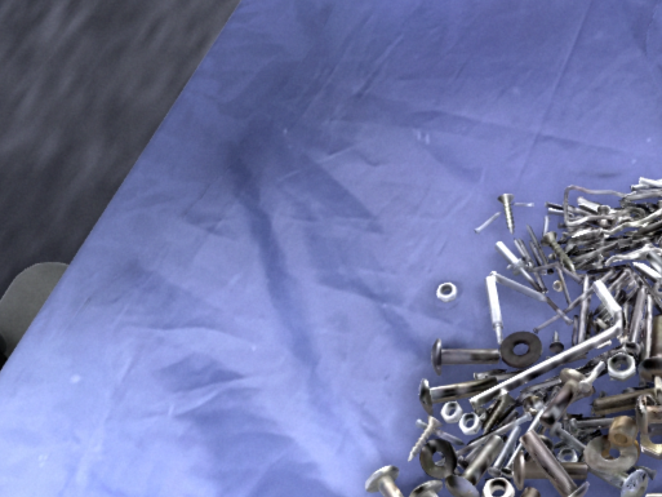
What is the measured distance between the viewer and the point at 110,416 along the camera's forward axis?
512 mm

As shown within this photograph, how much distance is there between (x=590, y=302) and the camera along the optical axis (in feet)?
1.62

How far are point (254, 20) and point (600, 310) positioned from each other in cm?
20.9

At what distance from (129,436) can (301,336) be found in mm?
68

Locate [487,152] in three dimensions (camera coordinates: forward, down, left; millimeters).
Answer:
(546, -35, -57)

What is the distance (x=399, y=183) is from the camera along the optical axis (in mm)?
546

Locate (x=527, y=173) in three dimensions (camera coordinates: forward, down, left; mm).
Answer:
(536, -27, -71)

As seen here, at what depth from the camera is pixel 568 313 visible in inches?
19.51

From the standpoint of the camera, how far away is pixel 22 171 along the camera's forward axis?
1662 millimetres

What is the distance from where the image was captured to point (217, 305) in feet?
1.73

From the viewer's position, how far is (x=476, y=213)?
53.0 centimetres

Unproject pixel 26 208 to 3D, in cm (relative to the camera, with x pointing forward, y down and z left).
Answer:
(162.6, -4.3, 32.9)

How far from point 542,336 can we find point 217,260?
0.410 feet

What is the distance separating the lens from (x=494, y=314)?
497 mm

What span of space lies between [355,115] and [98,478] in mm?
172

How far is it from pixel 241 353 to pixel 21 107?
4.165ft

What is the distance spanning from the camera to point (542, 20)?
1.906ft

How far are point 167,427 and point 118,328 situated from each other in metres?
0.05
